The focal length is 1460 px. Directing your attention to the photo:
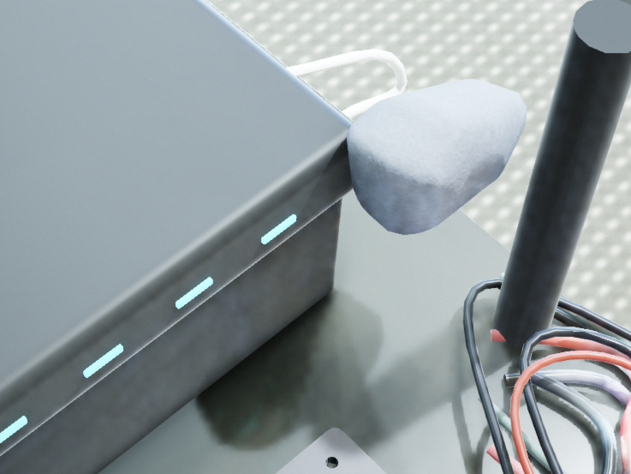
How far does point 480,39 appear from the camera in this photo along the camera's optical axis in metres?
1.882

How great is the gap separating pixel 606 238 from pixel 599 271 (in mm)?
48

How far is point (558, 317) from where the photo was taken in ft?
2.509

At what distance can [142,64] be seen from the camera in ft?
2.221

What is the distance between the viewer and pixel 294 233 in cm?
67.4

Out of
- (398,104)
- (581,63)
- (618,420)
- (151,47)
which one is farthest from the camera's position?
(618,420)

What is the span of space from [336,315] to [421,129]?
0.169 meters

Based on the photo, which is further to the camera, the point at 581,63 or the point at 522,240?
the point at 522,240

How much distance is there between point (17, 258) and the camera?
0.613m

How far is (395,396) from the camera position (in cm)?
73.4

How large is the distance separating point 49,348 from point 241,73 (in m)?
0.166

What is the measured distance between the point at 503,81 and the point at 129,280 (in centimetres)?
129.3

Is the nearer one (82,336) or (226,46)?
(82,336)

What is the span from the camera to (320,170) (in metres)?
0.652

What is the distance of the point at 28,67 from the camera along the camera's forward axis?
67.3 centimetres

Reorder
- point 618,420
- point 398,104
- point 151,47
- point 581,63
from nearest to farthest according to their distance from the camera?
1. point 581,63
2. point 398,104
3. point 151,47
4. point 618,420

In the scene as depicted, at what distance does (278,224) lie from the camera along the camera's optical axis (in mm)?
655

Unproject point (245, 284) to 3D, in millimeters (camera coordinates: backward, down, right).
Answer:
(-685, 22, -33)

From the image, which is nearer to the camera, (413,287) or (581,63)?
(581,63)

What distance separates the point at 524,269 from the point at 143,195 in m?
0.191

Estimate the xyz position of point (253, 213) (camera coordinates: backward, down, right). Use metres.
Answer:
(-0.635, -0.010, -0.027)

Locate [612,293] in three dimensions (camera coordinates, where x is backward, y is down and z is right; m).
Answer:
(-1.672, 0.065, 0.340)

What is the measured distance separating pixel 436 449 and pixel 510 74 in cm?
119.0
